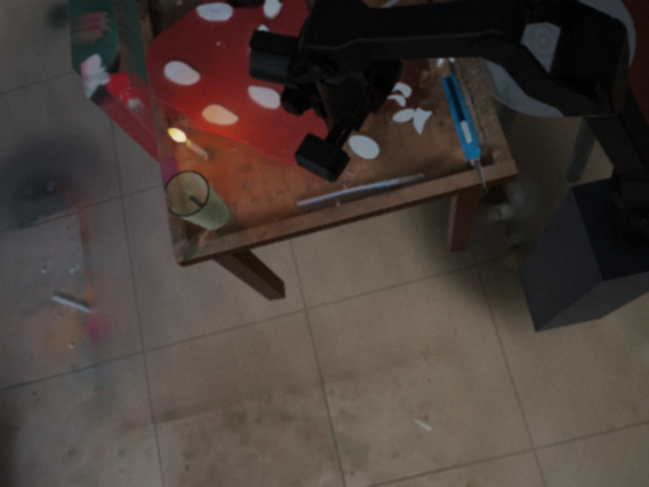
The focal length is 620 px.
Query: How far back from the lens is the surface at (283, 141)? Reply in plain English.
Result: The depth is 37.4 inches.
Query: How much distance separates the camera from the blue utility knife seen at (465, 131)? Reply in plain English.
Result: The depth is 35.9 inches.
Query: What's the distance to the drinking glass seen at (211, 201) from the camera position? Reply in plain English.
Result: The drinking glass seen at (211, 201) sits about 33.6 inches away.
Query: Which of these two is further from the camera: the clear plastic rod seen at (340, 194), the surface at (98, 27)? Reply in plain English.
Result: The surface at (98, 27), by depth.
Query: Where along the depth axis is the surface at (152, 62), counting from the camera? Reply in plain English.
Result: The surface at (152, 62) sits about 40.0 inches away.
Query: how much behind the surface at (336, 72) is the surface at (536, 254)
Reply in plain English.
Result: Close to 20.9 inches.
